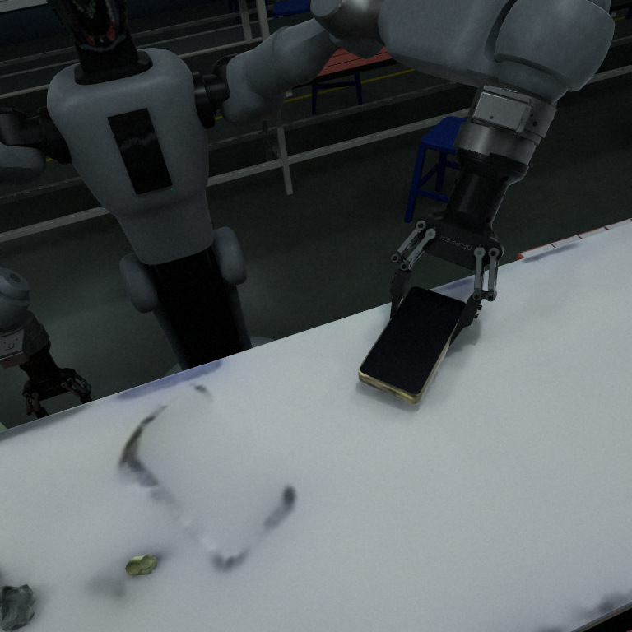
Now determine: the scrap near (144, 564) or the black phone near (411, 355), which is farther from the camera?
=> the black phone
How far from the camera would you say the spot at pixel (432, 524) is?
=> 17.9 inches
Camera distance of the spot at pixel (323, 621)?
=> 16.1 inches
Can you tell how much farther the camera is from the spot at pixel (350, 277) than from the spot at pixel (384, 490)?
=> 81.0 inches
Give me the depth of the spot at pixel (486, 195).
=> 19.8 inches
